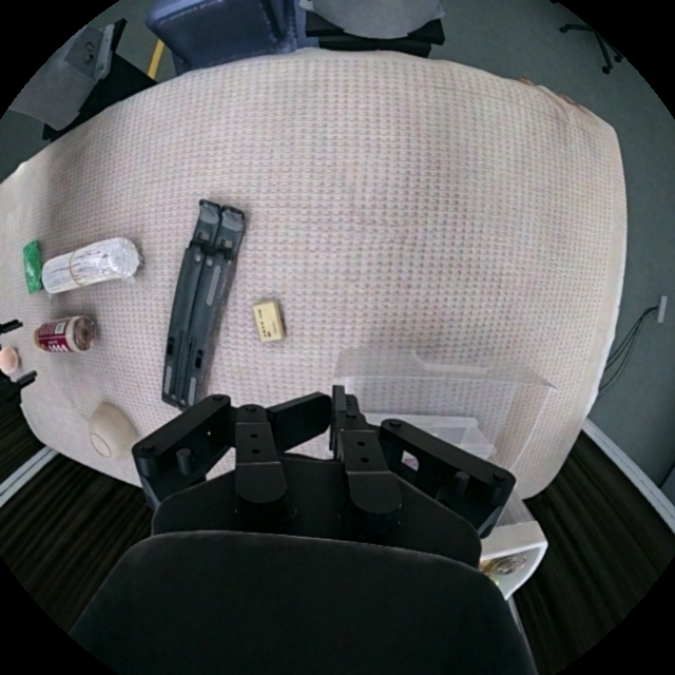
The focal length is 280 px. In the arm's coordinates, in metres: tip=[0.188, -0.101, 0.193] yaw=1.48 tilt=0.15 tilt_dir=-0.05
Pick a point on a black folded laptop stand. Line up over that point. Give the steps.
Black folded laptop stand: at (193, 308)
Spot straight below the gripper: (335, 324)
Gap right in the picture ≈ -0.165 m
Gap up in the picture ≈ 0.012 m
Picture right, in the arm's axes = (cos(yaw), sin(yaw)) = (cos(1.48), sin(1.48)) = (0.091, 0.996)
Picture up, in the arm's axes = (-sin(yaw), cos(yaw)) = (-0.996, 0.091)
Move = gap right × picture right + gap up × picture up = -0.165 × (0.091, 0.996) + 0.012 × (-0.996, 0.091) = (-0.027, -0.163) m
New position = tip + move = (0.188, -0.101) + (-0.027, -0.163) = (0.161, -0.264) m
Distance to move = √((-0.027)² + (-0.163)²) = 0.165 m
Lined up already (within 0.02 m)? 0.165 ≥ 0.02, so no
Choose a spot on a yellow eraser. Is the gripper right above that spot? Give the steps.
Yellow eraser: at (269, 319)
Spot straight below the gripper: (335, 324)
Gap right in the picture ≈ -0.071 m
Gap up in the picture ≈ 0.006 m
Picture right, in the arm's axes = (cos(yaw), sin(yaw)) = (cos(1.48), sin(1.48)) = (0.091, 0.996)
Picture up, in the arm's axes = (-sin(yaw), cos(yaw)) = (-0.996, 0.091)
Move = gap right × picture right + gap up × picture up = -0.071 × (0.091, 0.996) + 0.006 × (-0.996, 0.091) = (-0.012, -0.070) m
New position = tip + move = (0.188, -0.101) + (-0.012, -0.070) = (0.176, -0.171) m
Distance to move = √((-0.012)² + (-0.070)²) = 0.071 m
Lined up (within 0.02 m)? 0.071 ≥ 0.02, so no
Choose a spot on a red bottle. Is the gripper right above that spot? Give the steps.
Red bottle: at (74, 327)
Spot straight below the gripper: (335, 324)
Gap right in the picture ≈ -0.370 m
Gap up in the picture ≈ -0.015 m
Picture right, in the arm's axes = (cos(yaw), sin(yaw)) = (cos(1.48), sin(1.48)) = (0.091, 0.996)
Picture up, in the arm's axes = (-sin(yaw), cos(yaw)) = (-0.996, 0.091)
Move = gap right × picture right + gap up × picture up = -0.370 × (0.091, 0.996) + (-0.015) × (-0.996, 0.091) = (-0.019, -0.370) m
New position = tip + move = (0.188, -0.101) + (-0.019, -0.370) = (0.169, -0.471) m
Distance to move = √((-0.019)² + (-0.370)²) = 0.370 m
Lined up (within 0.02 m)? 0.370 ≥ 0.02, so no
